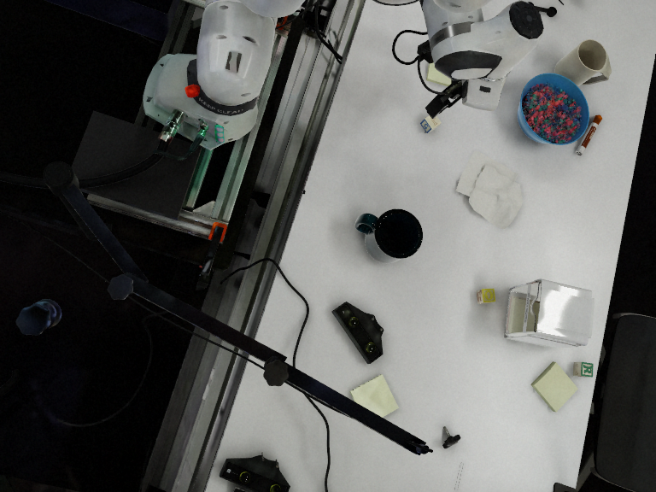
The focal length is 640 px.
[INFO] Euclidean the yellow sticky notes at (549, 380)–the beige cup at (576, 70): 0.72 m.
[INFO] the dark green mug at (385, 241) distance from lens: 1.37 m.
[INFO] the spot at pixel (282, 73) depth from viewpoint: 1.39 m.
